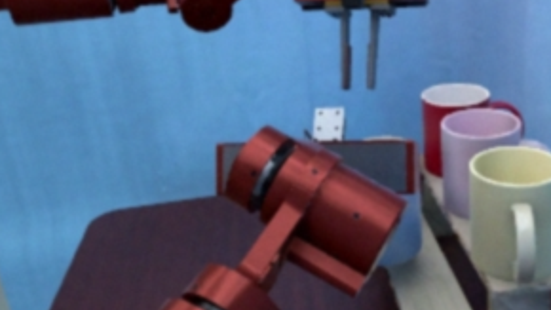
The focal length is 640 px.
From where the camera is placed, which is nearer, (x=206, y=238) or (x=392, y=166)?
(x=392, y=166)

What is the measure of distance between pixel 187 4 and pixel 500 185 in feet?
1.392

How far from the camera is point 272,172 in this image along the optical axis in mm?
361

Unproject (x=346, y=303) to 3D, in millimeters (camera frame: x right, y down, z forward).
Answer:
(83, 170, 742)

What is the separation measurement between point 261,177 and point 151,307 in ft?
1.582

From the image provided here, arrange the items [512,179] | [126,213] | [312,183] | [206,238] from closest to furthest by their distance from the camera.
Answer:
[312,183] → [512,179] → [206,238] → [126,213]

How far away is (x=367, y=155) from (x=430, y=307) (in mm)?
218

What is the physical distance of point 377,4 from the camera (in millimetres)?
746

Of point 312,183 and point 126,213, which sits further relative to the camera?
point 126,213

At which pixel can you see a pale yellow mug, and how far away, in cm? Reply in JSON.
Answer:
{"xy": [504, 234], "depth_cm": 54.0}

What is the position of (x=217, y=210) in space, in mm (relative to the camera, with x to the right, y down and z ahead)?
(-87, 83, 990)

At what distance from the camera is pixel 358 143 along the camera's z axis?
50.2 centimetres

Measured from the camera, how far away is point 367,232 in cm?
34.0

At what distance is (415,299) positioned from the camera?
2.126 feet

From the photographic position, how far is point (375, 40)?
759mm

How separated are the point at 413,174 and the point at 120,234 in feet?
1.917

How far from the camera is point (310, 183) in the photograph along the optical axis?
348mm

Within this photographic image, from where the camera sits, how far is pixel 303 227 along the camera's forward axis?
353mm
